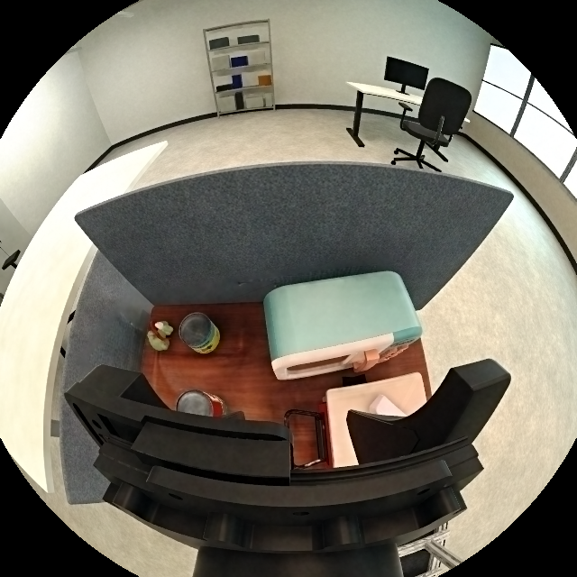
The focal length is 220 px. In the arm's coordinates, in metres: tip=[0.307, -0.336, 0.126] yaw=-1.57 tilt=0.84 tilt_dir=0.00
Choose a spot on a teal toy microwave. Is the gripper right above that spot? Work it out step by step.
Teal toy microwave: pixel (320, 333)
Spot straight below the gripper: (295, 412)
Error right in the image ≈ 0.030 m
Error up in the image ≈ 0.093 m
Image right, in the arm's axes = (cos(yaw), sin(yaw)) = (cos(-1.57), sin(-1.57)) = (0.001, -1.000)
Image up, in the arm's axes = (-sin(yaw), cos(yaw)) = (1.000, 0.001)
Move = error right × image right + error up × image up = 0.030 × (0.001, -1.000) + 0.093 × (1.000, 0.001) = (0.093, -0.030) m
New position = tip + move = (0.307, -0.336) + (0.093, -0.030) = (0.400, -0.366) m
Distance to move = √(0.093² + (-0.030)²) = 0.098 m
Lined up (within 0.02 m)? 0.098 ≥ 0.02, so no
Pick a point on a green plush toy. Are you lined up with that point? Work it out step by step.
Green plush toy: pixel (159, 342)
Spot straight below the gripper: (295, 412)
Error right in the image ≈ -0.268 m
Error up in the image ≈ 0.111 m
Image right, in the arm's axes = (cos(yaw), sin(yaw)) = (cos(-1.57), sin(-1.57)) = (0.001, -1.000)
Image up, in the arm's axes = (-sin(yaw), cos(yaw)) = (1.000, 0.001)
Move = error right × image right + error up × image up = -0.268 × (0.001, -1.000) + 0.111 × (1.000, 0.001) = (0.111, 0.268) m
New position = tip + move = (0.307, -0.336) + (0.111, 0.268) = (0.418, -0.068) m
Distance to move = √(0.111² + 0.268²) = 0.290 m
Lined up (within 0.02 m)? 0.290 ≥ 0.02, so no
